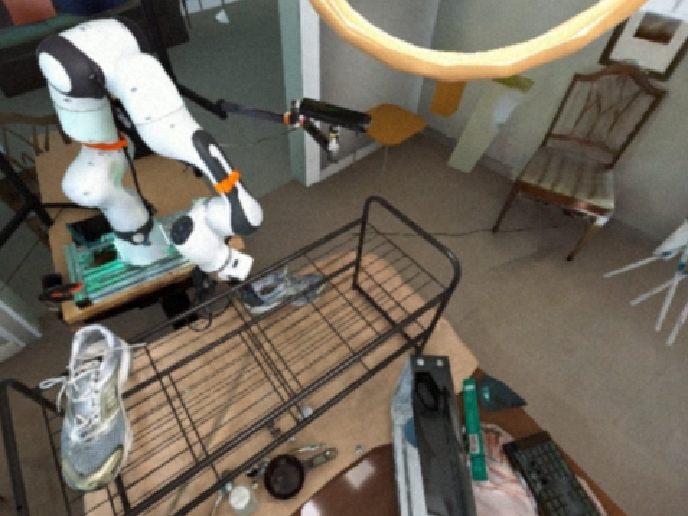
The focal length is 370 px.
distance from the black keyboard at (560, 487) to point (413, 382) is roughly 456 millimetres
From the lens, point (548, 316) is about 2089 millimetres away.
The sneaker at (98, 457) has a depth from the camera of 521 millimetres.
